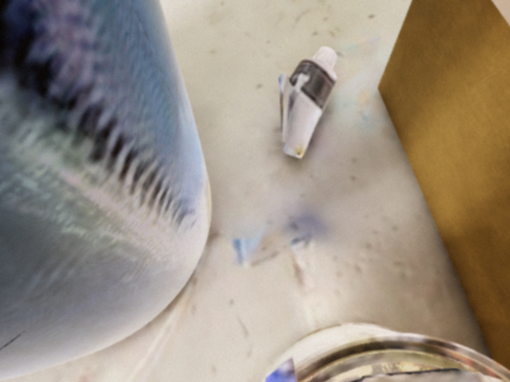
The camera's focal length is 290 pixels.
Could you tell me how long the small white container near (x=300, y=94) is in the real world? Answer in a sentence. In real life, the small white container near (x=300, y=94) is about 2.6 inches long.
Say the depth of the small white container near (x=300, y=94). Answer in a sentence. From the viewpoint of this photo, the small white container near (x=300, y=94) is 8.6 inches away.
